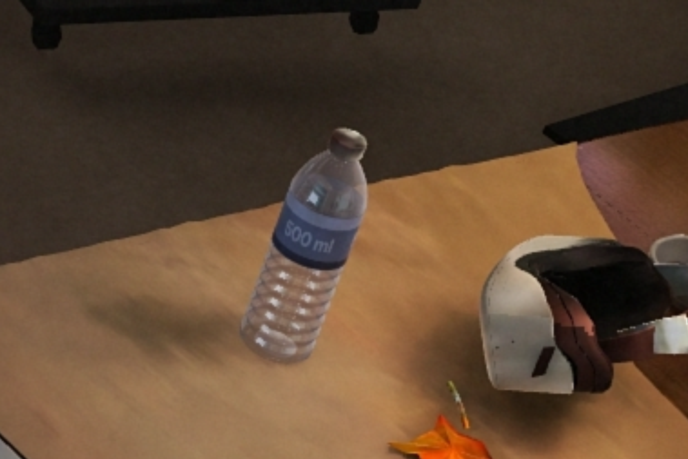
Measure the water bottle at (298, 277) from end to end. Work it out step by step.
Real span: about 20.1 cm
Endpoints: (268, 360), (352, 130)
Apparent span = sqrt((352 - 268)^2 + (360 - 130)^2) = 245 px
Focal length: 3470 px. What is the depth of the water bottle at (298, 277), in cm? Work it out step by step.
Distance = focal length * real span / apparent span = 3470 * 20.1 / 245 = 284.7 cm
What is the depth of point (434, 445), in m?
2.711
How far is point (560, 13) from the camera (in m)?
5.302
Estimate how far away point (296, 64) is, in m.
4.880
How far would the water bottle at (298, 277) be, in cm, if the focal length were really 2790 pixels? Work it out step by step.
Distance = focal length * real span / apparent span = 2790 * 20.1 / 245 = 228.9 cm
